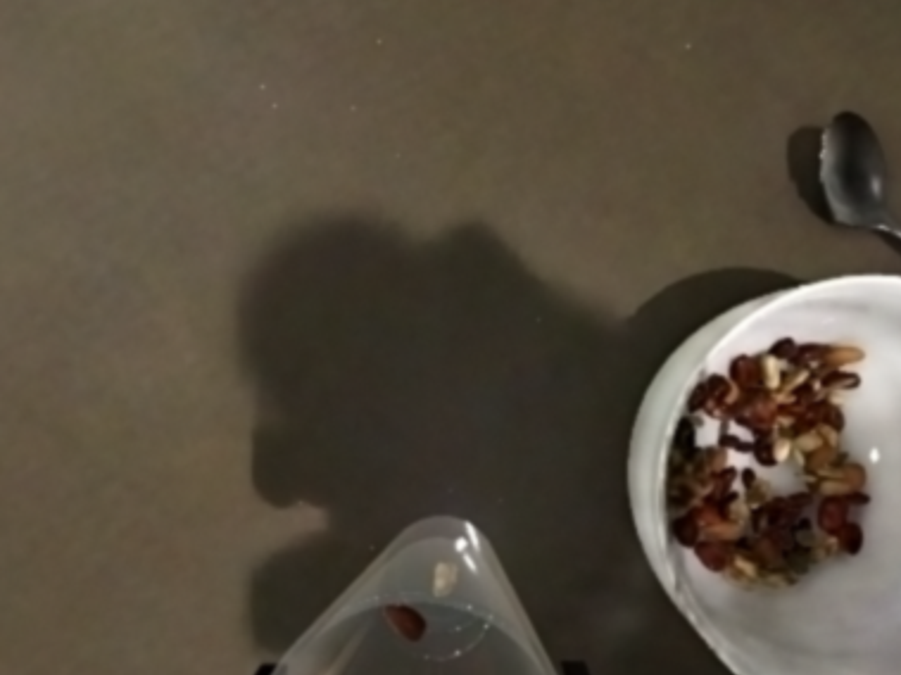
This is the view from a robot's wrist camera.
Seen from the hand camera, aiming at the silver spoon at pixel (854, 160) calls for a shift up.
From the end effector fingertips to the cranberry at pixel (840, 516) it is 7.9 inches.
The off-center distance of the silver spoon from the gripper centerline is 8.5 inches right.
